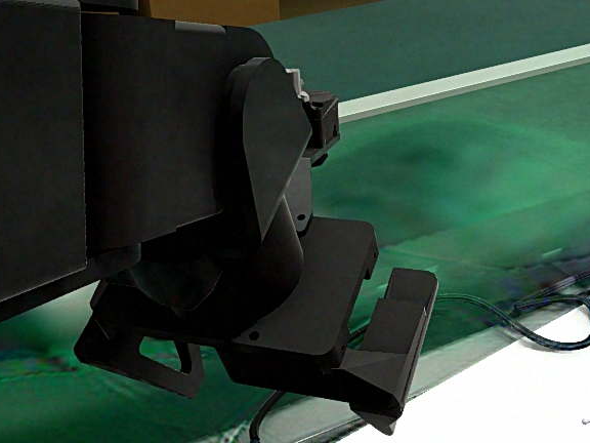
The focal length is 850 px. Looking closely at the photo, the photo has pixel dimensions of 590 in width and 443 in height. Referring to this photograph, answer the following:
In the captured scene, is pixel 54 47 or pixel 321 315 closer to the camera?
pixel 54 47

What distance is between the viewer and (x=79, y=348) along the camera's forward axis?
367mm

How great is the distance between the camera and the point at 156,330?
1.071 ft

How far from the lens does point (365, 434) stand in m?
0.530

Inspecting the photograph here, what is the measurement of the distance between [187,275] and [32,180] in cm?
11.4

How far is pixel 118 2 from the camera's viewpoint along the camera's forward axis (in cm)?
21.4

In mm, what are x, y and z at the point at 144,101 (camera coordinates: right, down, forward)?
(-38, -30, 217)

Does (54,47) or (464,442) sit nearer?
(54,47)

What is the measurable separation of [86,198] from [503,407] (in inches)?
15.78

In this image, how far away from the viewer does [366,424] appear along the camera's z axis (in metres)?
0.541

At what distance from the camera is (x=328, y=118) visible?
385mm

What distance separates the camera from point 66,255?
0.190m

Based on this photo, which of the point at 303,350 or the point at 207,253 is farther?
the point at 303,350

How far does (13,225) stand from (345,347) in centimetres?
16.8

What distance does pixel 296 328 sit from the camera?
1.022 feet

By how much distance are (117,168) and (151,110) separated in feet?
0.061

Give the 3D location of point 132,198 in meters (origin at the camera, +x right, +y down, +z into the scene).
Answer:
(-0.041, -0.006, 0.217)
